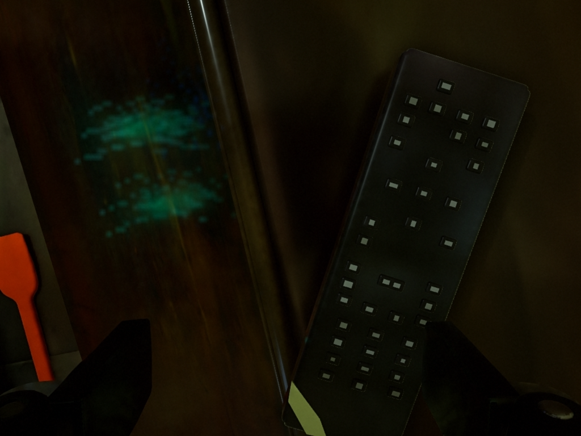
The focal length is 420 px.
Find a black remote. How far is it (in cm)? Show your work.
Location: (406, 251)
Endpoints: (338, 233), (462, 274)
Size in the image = sqrt((462 - 338)^2 + (274 - 233)^2) = 131 px
True size ≈ 5.2 cm
Depth = focal length * true size / size in the image = 420 * 5.2 / 131 = 16.7 cm
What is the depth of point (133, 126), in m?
0.243
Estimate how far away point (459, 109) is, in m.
0.159
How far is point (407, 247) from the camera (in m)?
0.167
